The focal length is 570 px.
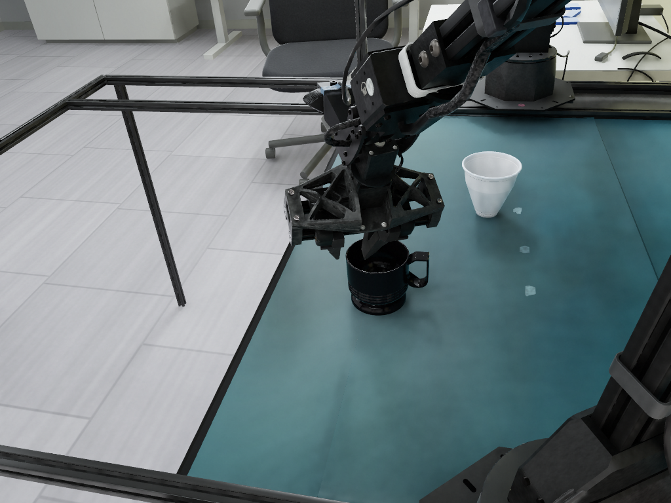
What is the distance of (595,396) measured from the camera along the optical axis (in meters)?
0.560

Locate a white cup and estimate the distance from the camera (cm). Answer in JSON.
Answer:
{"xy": [479, 168], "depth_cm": 83.6}

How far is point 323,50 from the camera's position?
2.423 metres

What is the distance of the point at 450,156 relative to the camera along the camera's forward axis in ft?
3.255

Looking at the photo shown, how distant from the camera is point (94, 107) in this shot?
4.223 ft

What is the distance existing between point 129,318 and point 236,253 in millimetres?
443

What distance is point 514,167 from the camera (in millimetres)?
809

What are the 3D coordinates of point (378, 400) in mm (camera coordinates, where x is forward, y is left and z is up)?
(573, -43, -149)

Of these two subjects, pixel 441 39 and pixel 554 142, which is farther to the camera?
pixel 554 142

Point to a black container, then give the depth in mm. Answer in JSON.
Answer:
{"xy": [392, 278], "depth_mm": 642}

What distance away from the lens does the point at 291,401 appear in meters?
0.580

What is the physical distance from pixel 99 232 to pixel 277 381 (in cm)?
186.9

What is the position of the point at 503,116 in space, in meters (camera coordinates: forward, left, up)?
(1.111, -0.326, 0.263)

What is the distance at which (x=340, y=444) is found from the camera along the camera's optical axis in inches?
21.02

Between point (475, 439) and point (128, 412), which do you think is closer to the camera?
point (475, 439)

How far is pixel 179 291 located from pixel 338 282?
119.3 cm

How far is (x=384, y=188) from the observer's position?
520mm

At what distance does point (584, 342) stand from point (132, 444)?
1185mm
